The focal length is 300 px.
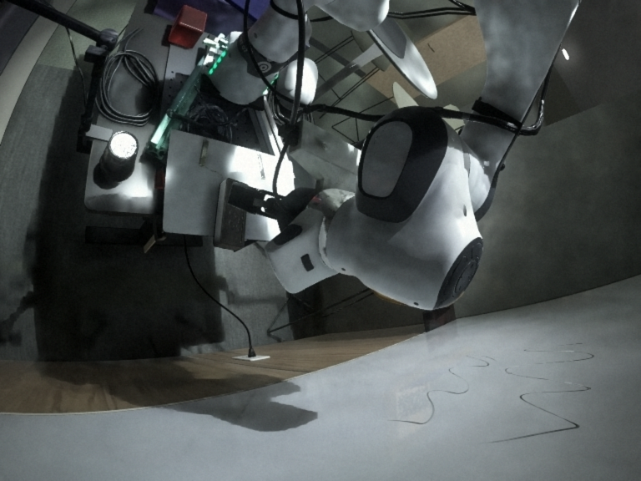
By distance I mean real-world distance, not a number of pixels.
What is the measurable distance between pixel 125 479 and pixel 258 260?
1551mm

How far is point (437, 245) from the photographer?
0.212 meters

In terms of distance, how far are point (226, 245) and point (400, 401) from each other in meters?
0.372

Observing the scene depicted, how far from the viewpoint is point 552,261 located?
3.285 ft

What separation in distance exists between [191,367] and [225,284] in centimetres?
68.9

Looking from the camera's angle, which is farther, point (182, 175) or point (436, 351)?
point (436, 351)

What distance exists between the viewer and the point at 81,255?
3.314 feet

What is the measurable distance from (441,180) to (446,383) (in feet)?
1.015

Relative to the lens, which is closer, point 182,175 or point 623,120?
point 182,175

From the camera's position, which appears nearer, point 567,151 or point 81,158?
point 567,151

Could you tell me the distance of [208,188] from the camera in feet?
1.704

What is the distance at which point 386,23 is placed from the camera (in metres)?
1.445

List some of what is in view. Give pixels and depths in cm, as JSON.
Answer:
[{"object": "metal cup", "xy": [118, 151], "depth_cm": 39.2}, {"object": "cable coil", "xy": [123, 53], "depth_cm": 45.8}, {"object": "red box", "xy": [189, 17], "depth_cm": 53.9}]

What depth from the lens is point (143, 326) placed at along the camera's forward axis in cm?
113.9

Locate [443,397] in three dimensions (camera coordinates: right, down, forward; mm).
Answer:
(155, 198, 317)

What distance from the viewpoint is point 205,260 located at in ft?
4.783

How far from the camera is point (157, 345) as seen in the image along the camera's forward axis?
1.158 m

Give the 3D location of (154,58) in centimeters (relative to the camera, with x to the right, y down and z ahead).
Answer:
(-39.3, -43.3, 53.8)
